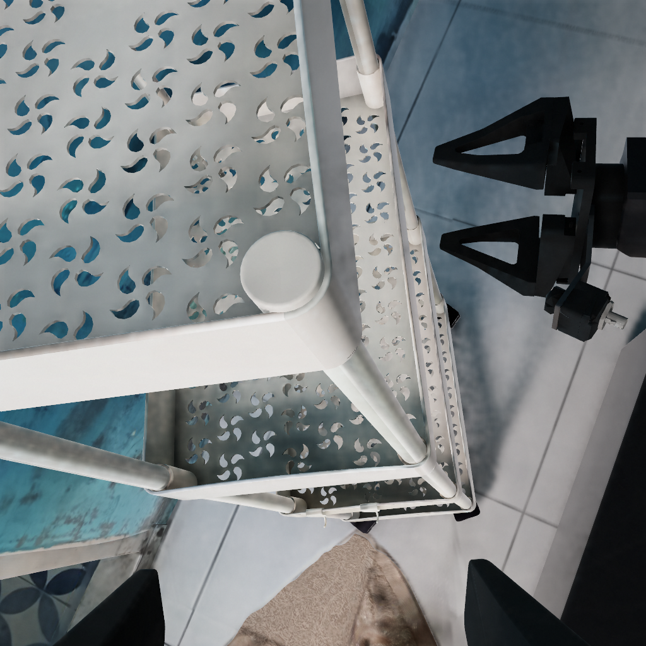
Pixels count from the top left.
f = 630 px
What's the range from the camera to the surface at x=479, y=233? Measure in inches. 19.5 inches.
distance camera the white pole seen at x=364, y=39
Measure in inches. 17.8 inches.
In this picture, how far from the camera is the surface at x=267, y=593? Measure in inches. 37.8 inches.
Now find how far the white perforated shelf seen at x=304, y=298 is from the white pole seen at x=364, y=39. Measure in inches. 14.7 inches.
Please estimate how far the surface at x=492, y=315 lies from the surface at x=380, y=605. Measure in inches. 18.4 inches.
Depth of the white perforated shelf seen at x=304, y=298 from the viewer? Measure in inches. 5.4 inches.
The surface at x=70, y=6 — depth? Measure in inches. 10.2 inches.
